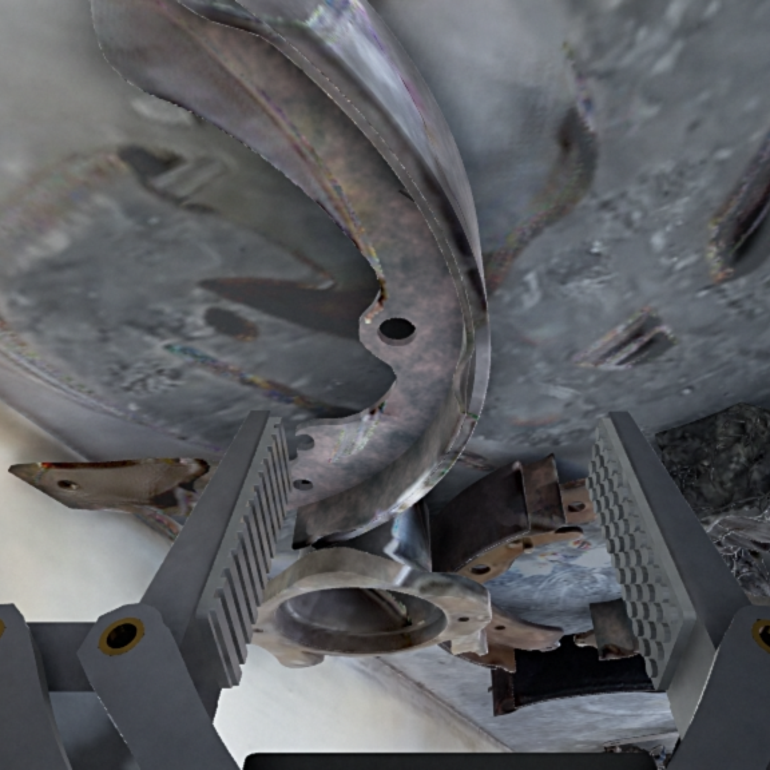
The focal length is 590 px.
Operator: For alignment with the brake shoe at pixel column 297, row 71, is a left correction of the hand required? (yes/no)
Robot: Yes
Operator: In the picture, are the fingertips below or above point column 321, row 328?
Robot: Below
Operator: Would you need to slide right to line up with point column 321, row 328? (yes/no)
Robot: No
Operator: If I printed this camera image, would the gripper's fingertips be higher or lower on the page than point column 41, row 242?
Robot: Lower
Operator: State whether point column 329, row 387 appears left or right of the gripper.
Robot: Left
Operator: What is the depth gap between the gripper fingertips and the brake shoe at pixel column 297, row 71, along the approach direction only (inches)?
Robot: About 0.5in
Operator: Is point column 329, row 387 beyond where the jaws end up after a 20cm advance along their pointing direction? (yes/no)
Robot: No
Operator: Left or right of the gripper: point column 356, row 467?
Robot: Left
